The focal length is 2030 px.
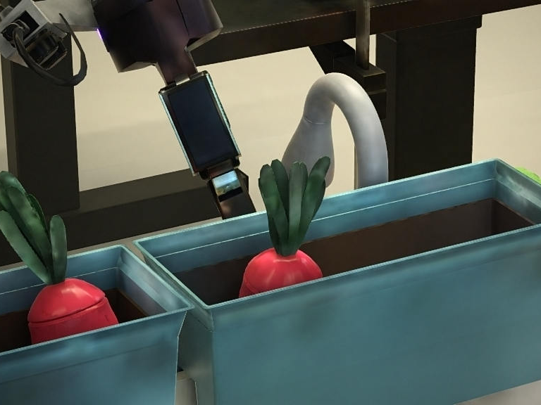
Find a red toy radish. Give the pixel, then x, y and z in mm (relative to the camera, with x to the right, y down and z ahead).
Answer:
(84, 313), at (-104, 62, 1140)

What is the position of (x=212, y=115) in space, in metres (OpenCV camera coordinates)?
(-0.036, -0.054, 1.270)

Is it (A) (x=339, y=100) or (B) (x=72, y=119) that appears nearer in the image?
(A) (x=339, y=100)

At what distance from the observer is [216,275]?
123.1 cm

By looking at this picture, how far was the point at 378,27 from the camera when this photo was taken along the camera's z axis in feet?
5.57

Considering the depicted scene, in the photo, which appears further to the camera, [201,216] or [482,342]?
[201,216]

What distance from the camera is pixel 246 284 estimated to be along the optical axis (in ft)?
3.91

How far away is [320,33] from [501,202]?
40.7 cm

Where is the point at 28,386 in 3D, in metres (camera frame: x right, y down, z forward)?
(-0.131, 0.100, 1.103)

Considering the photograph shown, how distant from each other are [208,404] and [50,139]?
5.514ft

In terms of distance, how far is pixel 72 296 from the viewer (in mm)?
1142

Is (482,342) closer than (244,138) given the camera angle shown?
Yes

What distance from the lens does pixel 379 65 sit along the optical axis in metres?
1.85

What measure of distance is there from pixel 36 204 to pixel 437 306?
9.82 inches

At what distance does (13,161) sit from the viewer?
2.83m

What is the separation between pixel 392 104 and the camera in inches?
72.62

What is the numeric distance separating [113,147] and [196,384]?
6.832ft

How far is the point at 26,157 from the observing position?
282.0 centimetres
